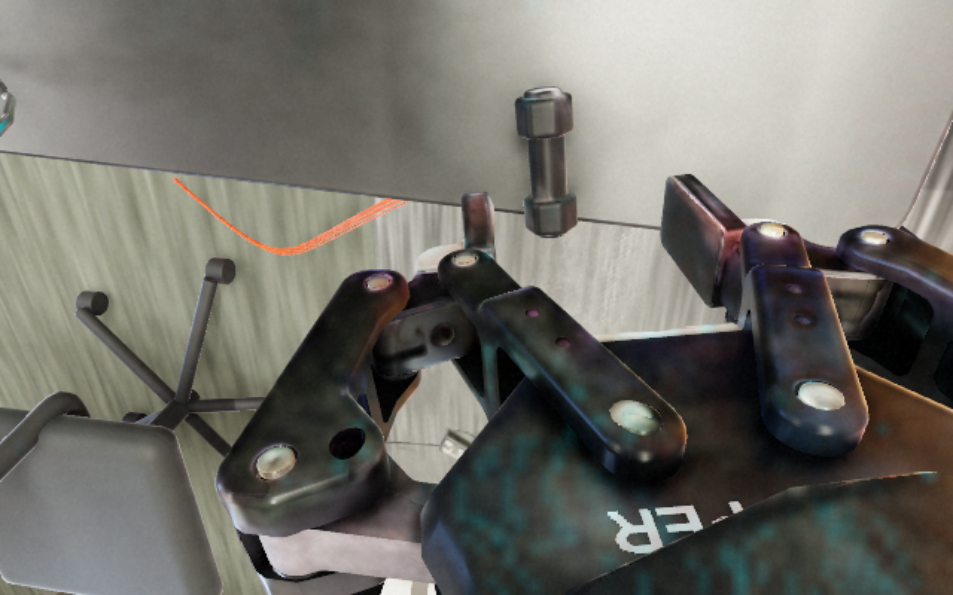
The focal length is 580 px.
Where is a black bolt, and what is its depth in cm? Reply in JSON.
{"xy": [554, 204], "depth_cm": 21.6}
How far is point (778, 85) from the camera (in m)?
0.204
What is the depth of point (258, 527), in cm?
7.8
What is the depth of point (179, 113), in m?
0.241
